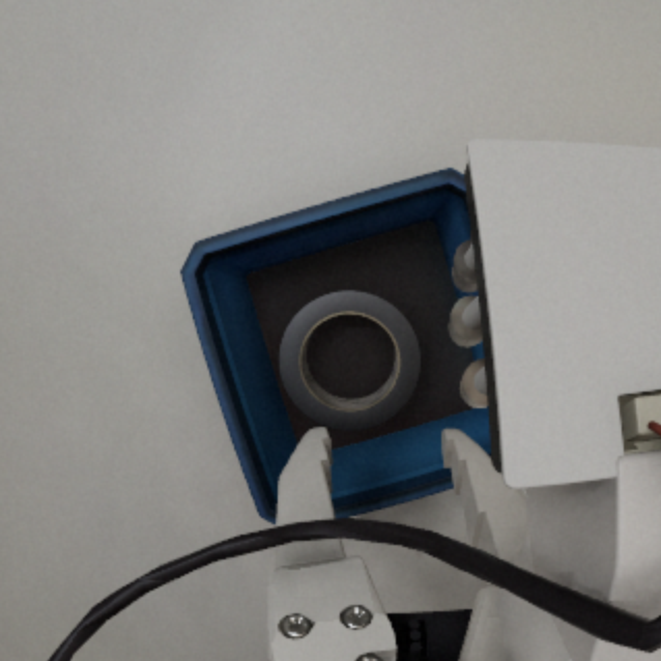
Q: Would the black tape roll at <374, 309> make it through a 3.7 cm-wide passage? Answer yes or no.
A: No
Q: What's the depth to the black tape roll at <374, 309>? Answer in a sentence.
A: It's roughly 21.1 cm from the lens.
